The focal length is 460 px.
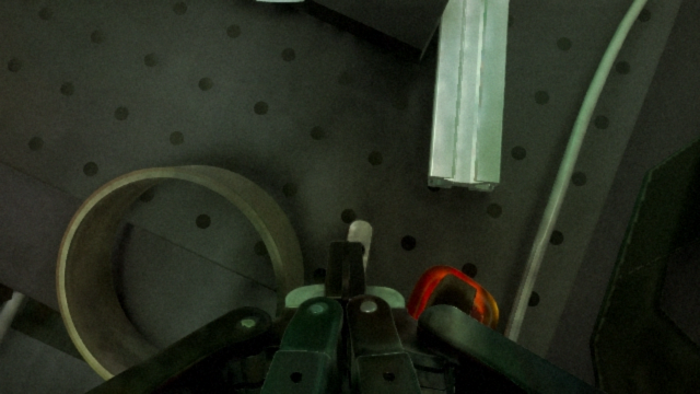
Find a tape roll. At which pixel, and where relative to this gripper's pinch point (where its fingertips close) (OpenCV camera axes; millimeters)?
(82, 268), offset (-95, 1, -4)

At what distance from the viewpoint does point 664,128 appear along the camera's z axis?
19.6 centimetres

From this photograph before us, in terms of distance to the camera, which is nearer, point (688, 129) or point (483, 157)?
point (483, 157)

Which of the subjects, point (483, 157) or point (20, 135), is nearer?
point (483, 157)

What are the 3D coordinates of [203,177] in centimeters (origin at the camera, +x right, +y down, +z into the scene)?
(-4.7, -0.6, 14.7)

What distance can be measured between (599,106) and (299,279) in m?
0.137

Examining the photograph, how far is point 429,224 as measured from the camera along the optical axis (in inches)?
7.01

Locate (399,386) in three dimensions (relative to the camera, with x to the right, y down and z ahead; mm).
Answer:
(10, 38, 92)

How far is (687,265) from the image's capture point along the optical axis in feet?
0.614

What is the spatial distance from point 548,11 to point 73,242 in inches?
8.00

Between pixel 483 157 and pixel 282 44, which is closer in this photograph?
pixel 483 157

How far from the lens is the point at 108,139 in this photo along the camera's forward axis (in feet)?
0.606

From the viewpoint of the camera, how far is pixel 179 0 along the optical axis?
19.4 cm

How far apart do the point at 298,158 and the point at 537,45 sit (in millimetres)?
109

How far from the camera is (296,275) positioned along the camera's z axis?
6.37 inches

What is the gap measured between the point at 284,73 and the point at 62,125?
0.303 ft

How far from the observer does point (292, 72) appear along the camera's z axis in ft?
0.618

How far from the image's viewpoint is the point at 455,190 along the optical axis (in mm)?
180
